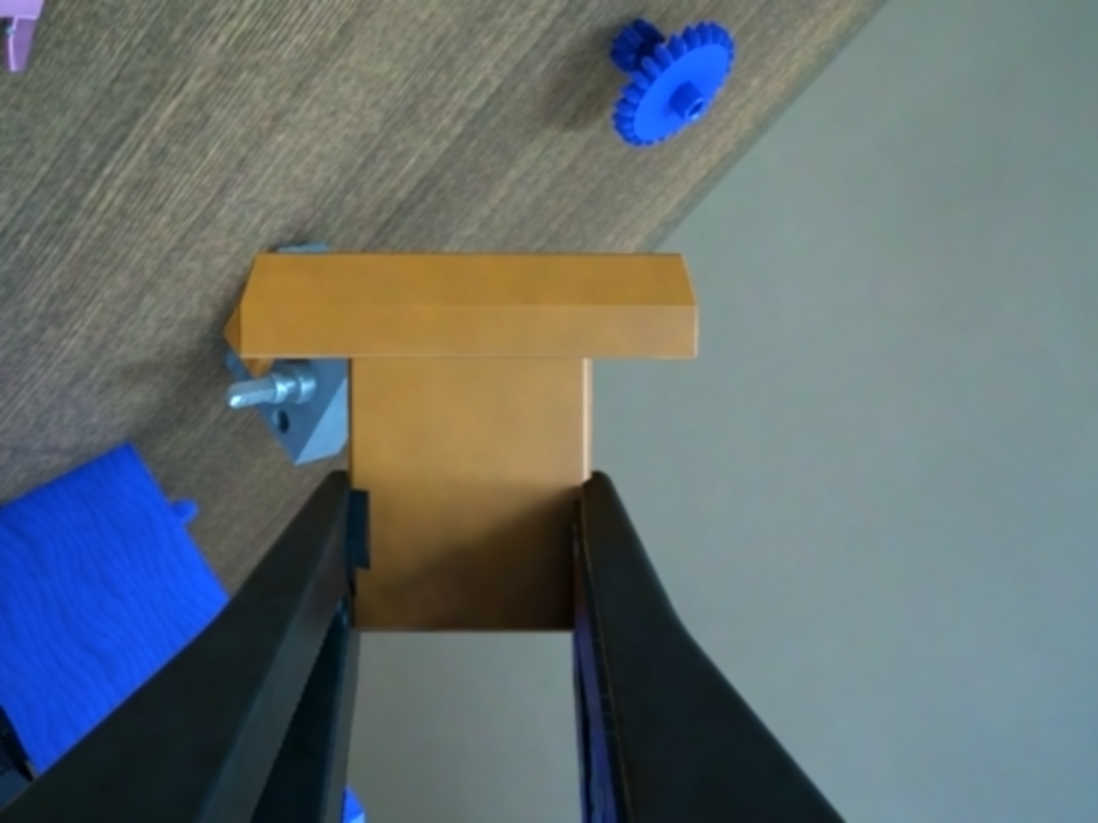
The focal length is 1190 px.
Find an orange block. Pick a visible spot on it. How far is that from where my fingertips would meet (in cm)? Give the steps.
Where the fingertips would meet: pixel (470, 504), depth ≈ 14.5 cm
Orange block: pixel (474, 398), depth ≈ 13.5 cm
Ahead = object depth - fingertip depth = 13.5 - 14.5 = -1.0 cm
Right of the fingertips ≈ 0.1 cm
Down from the fingertips ≈ -1.3 cm
Distance = √(ahead² + right² + down²) = √((-1.0)² + 0.1² + (-1.3)²) = 1.6 cm
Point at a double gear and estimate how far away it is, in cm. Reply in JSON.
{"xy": [700, 57], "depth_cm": 51.5}
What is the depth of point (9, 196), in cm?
38.9
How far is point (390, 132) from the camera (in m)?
0.490
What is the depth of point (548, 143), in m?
0.574
